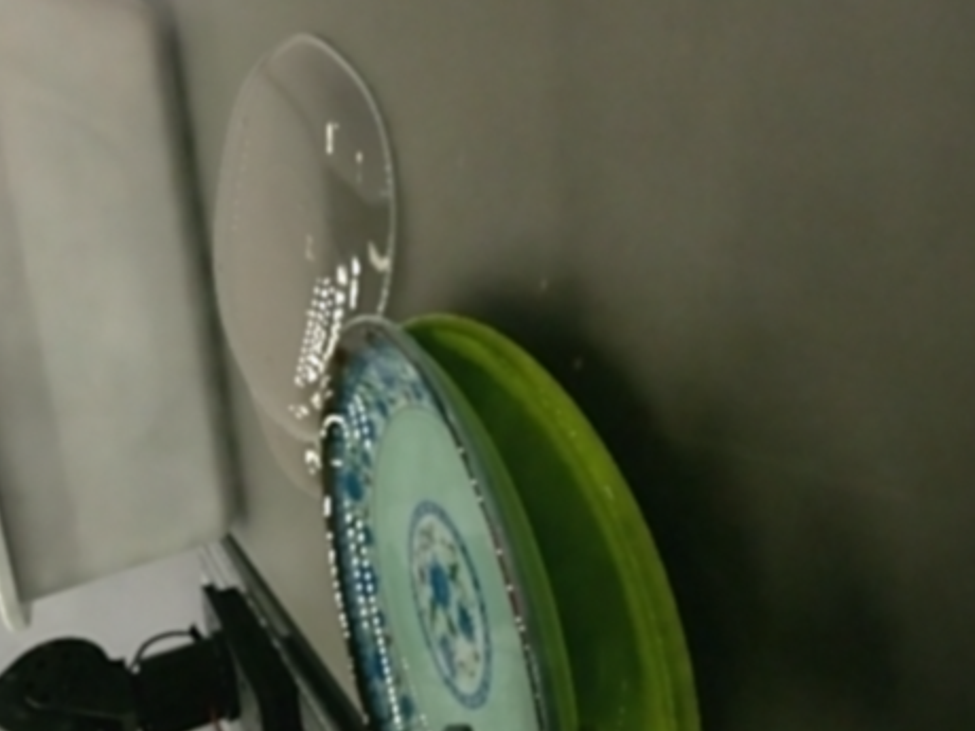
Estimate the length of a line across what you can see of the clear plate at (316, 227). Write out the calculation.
Physical size ≈ 14.4 cm
Edge pixels: (304, 33), (304, 440)
Size in the image = 440 - 33 = 407 px
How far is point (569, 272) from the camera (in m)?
0.137
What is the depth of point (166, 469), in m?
0.437
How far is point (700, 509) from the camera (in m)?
0.118
